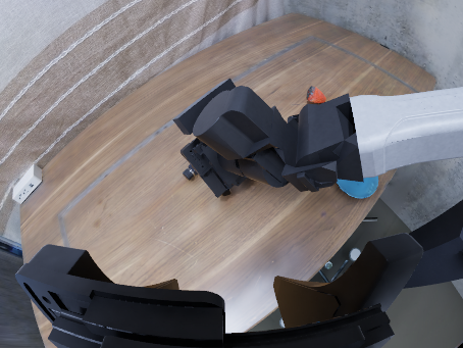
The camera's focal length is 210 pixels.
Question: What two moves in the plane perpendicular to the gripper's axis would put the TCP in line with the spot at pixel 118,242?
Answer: 20.9 cm to the left, 14.3 cm down.

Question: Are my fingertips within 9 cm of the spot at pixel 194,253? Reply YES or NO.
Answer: NO.

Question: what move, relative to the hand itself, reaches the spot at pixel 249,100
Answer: 2.0 cm to the right, 12.7 cm up, 8.3 cm forward.

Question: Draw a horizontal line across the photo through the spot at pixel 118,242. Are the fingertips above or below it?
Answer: Below.

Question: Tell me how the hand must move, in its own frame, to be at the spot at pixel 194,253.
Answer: 4.7 cm to the left, 12.6 cm down, 17.0 cm forward.

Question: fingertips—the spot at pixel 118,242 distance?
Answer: 32.5 cm.

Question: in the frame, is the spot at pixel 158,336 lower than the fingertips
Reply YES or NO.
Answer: YES.

